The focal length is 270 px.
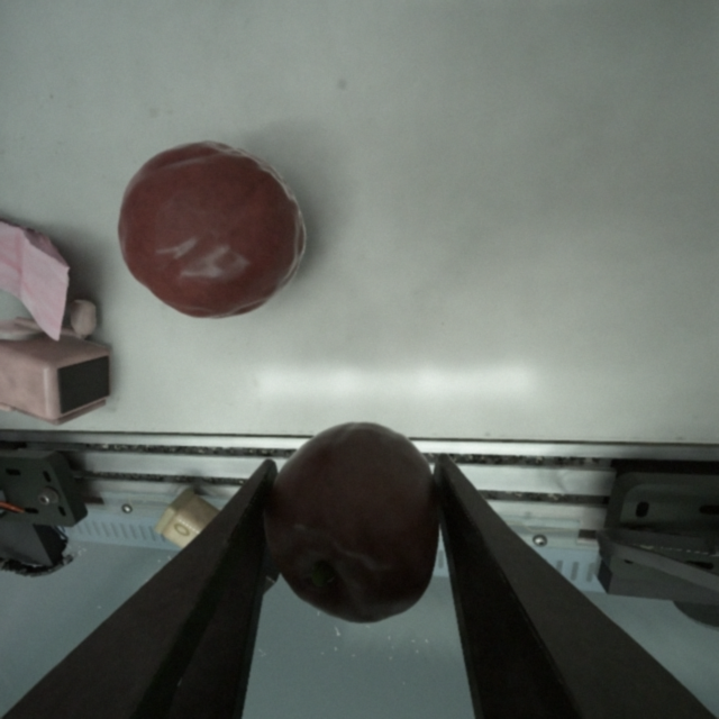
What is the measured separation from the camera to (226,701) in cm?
6.5

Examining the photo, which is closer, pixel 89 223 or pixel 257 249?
pixel 257 249

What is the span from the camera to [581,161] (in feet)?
0.448

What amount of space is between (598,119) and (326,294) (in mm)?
160

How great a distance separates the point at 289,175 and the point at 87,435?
27.5 centimetres

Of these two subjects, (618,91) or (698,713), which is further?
(618,91)

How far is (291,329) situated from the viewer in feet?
0.605

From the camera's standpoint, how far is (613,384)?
0.164 metres

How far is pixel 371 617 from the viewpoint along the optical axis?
69mm

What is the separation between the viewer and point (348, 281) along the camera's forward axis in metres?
0.170

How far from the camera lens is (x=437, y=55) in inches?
5.24

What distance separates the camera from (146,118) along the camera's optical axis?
160mm

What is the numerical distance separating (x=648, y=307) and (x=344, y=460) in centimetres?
18.7

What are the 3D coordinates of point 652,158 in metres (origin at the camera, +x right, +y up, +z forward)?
(0.141, 0.097, 0.132)

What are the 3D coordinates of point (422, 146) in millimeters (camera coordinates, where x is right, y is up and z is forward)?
(33, 112, 145)

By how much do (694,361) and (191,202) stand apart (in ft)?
0.861

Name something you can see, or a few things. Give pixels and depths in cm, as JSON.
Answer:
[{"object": "dark reddish-brown fruit", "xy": [176, 242], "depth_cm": 10.5}, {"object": "pink sheet", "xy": [37, 270], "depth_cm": 16.8}, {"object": "dark purple round fruit", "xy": [335, 489], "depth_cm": 7.0}]

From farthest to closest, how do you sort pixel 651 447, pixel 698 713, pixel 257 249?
pixel 651 447, pixel 257 249, pixel 698 713
